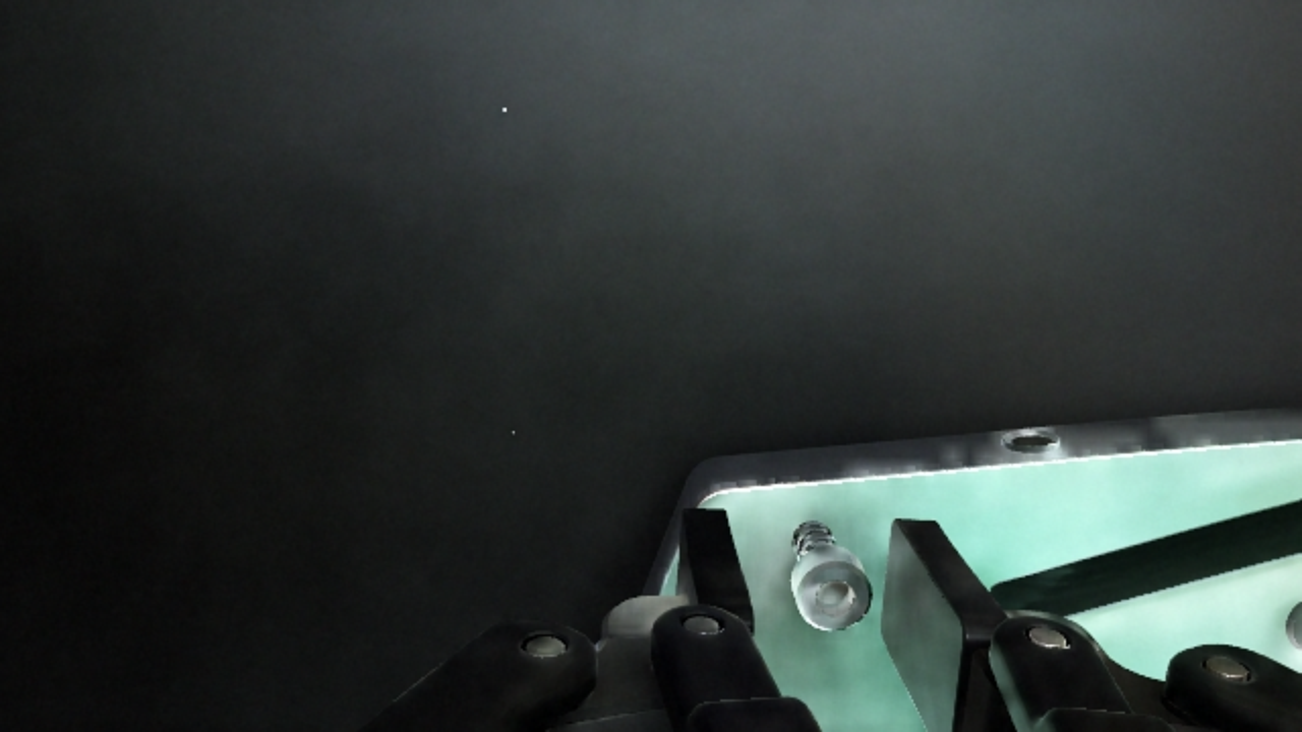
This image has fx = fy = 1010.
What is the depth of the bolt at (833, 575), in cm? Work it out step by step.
Real size ≈ 1.2 cm
Edge pixels: (791, 575), (866, 575)
Apparent size = 866 - 791 = 75 px
Distance = focal length × real size / apparent size = 1010 × 1.2 / 75 = 16.2 cm
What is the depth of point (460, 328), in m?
0.202
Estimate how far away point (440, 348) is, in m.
0.203
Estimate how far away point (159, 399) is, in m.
0.205
